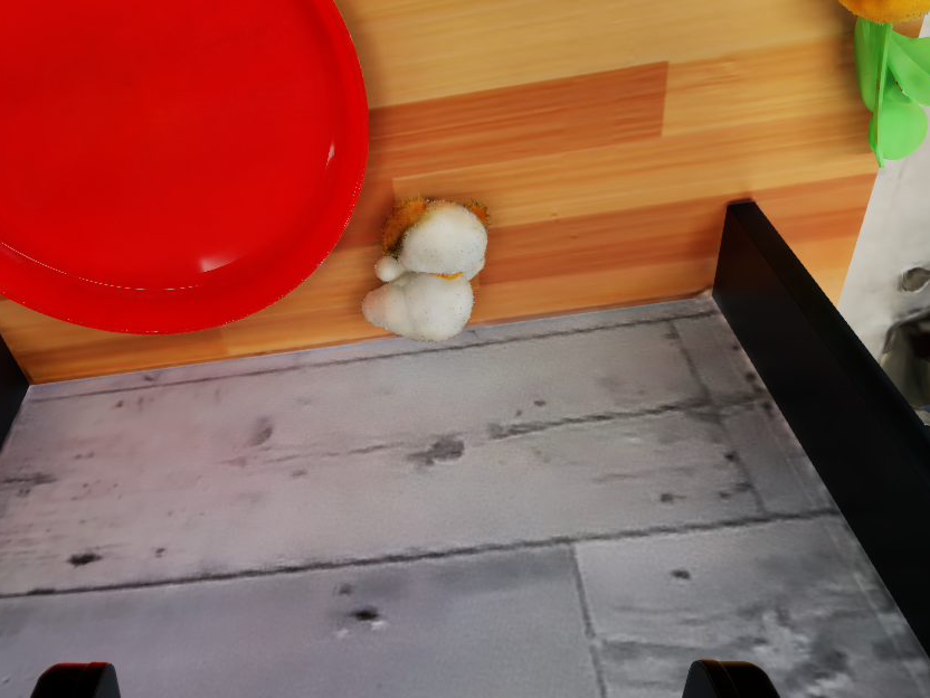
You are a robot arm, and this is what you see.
[request] Q: how far are the fingertips from the white plush animal? Roughly is fine.
[reply] 20 cm
[request] whats the distance gripper tips -> the point at column 653, row 179
Roughly is fine.
[reply] 26 cm
[request] If I wanted my jaws lined up with the point at column 400, row 191, how far would I slide sideways? Roughly is fine.
[reply] 1 cm to the right
[request] What's the depth to the point at column 400, row 191? Roughly is fine.
[reply] 30 cm
